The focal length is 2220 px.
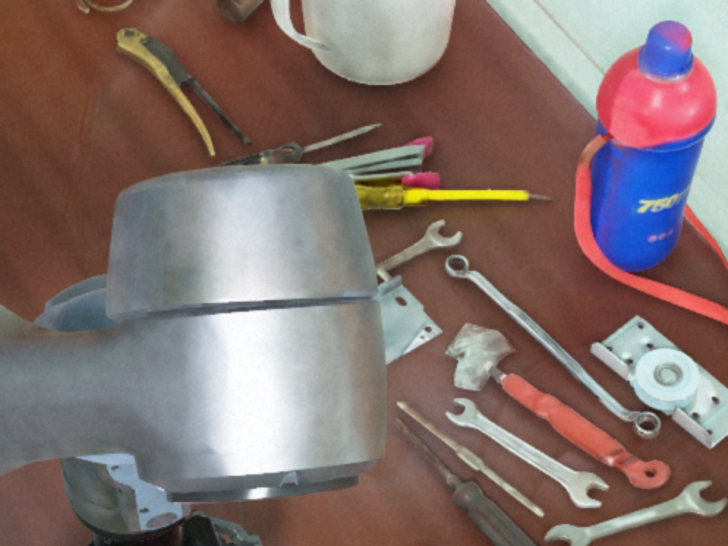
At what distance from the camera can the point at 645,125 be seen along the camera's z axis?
1513mm

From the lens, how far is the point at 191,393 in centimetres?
73.8

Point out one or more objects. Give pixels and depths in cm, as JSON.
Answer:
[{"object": "silver open-end wrench", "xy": [475, 420], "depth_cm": 155.5}, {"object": "yellow screwdriver", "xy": [393, 201], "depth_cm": 167.1}, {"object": "blue bottle", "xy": [615, 210], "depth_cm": 159.0}, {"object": "open end wrench", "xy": [421, 246], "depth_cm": 165.4}]

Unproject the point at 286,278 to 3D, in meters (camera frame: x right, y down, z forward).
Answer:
(-0.026, 0.002, 0.737)

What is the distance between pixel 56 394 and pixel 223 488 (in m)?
0.069

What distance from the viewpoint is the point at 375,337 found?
763 millimetres

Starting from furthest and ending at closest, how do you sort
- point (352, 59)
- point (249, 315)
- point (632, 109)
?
point (352, 59) → point (632, 109) → point (249, 315)

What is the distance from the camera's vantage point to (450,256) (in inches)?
64.69

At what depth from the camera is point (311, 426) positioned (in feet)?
2.422

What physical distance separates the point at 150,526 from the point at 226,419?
0.424 m

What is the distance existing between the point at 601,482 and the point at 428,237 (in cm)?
24.5

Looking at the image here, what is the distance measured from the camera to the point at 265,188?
742mm

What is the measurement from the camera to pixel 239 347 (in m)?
0.734

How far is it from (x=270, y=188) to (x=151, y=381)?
7.6 cm

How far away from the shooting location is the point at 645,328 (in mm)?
1610

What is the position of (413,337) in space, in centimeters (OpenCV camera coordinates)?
(3.6, 4.6, 160.3)

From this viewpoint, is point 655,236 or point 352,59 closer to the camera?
point 655,236

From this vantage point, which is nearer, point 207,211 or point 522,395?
point 207,211
